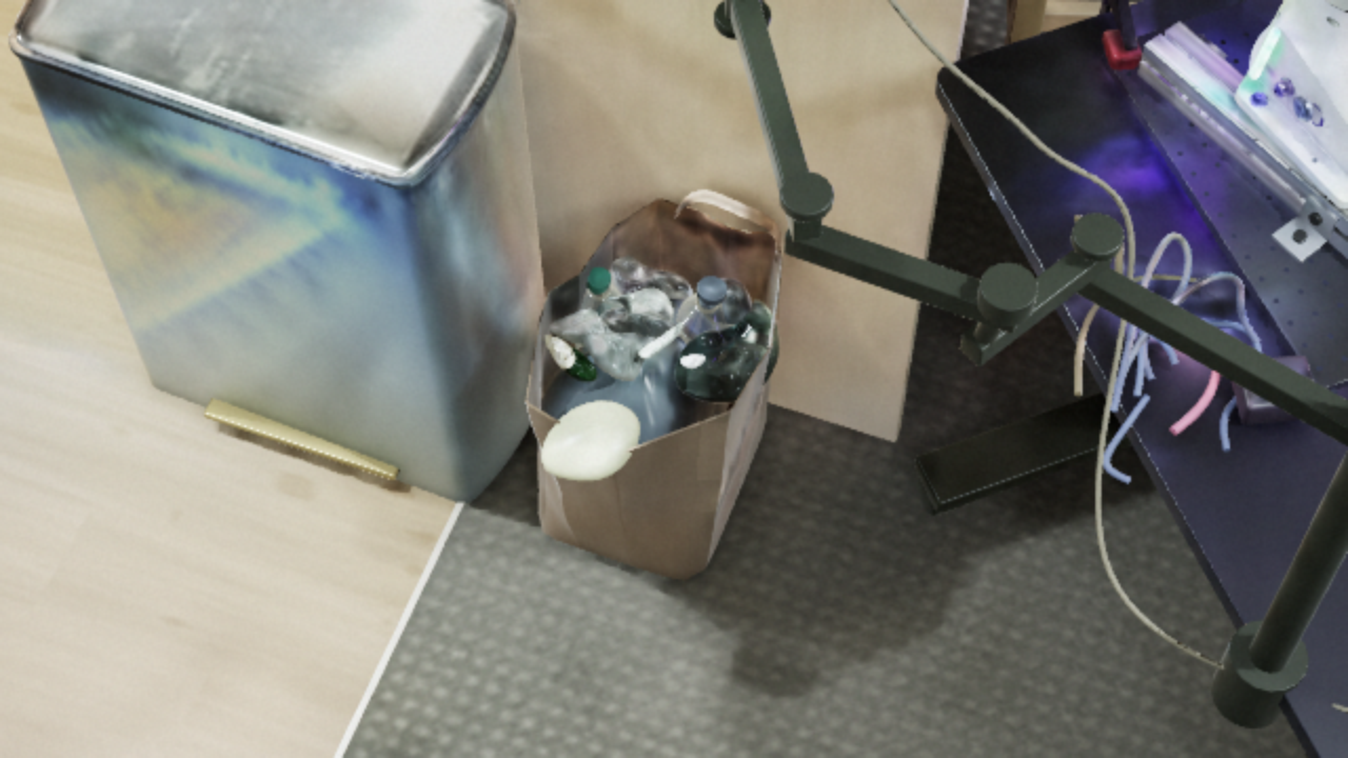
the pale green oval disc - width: 0.10 m
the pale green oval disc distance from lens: 2.34 m
